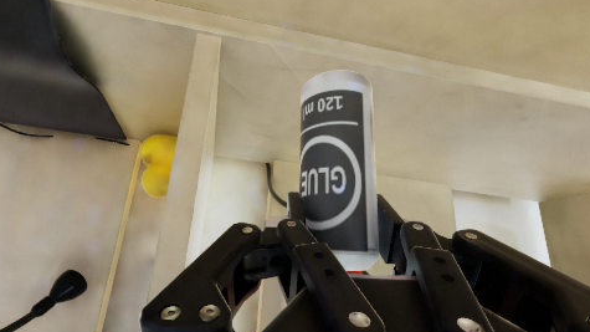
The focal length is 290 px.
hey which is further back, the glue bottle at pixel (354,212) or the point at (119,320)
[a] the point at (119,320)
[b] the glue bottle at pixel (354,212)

[a] the point at (119,320)

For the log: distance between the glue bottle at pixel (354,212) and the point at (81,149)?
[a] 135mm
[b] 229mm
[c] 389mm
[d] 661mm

[c] 389mm

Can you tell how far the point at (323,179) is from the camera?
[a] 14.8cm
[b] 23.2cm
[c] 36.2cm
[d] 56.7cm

[a] 14.8cm

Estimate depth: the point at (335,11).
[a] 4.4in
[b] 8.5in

[b] 8.5in

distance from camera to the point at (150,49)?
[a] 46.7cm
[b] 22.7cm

[b] 22.7cm

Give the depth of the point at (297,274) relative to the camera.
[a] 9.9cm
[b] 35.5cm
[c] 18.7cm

[a] 9.9cm

